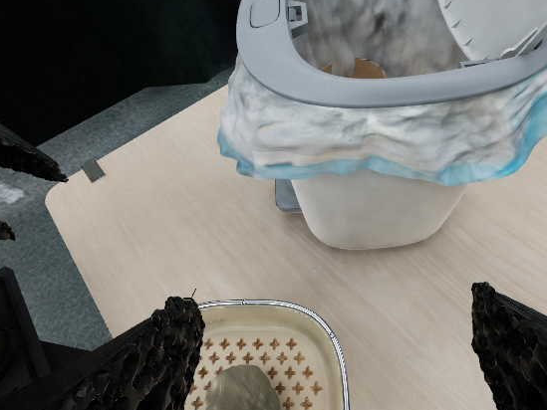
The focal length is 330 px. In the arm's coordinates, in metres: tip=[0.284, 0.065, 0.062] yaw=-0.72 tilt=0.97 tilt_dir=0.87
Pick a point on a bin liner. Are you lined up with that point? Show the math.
Bin liner: at (482, 138)
Spot straight below the gripper: (340, 360)
Error right in the picture: about 0.097 m
Error up in the picture: about 0.113 m
Picture right, in the arm's axes = (cos(yaw), sin(yaw)) = (cos(-0.72), sin(-0.72)) = (0.752, -0.659)
Picture up, in the arm's axes = (-sin(yaw), cos(yaw)) = (0.659, 0.752)
Move = error right * picture right + error up * picture up = 0.097 * (0.752, -0.659) + 0.113 * (0.659, 0.752) = (0.147, 0.021) m
New position = tip + move = (0.284, 0.065) + (0.147, 0.021) = (0.431, 0.086) m
Distance to move = sqrt(0.147^2 + 0.021^2) = 0.148 m
Lined up (within 0.02 m)? 0.148 >= 0.02, so no
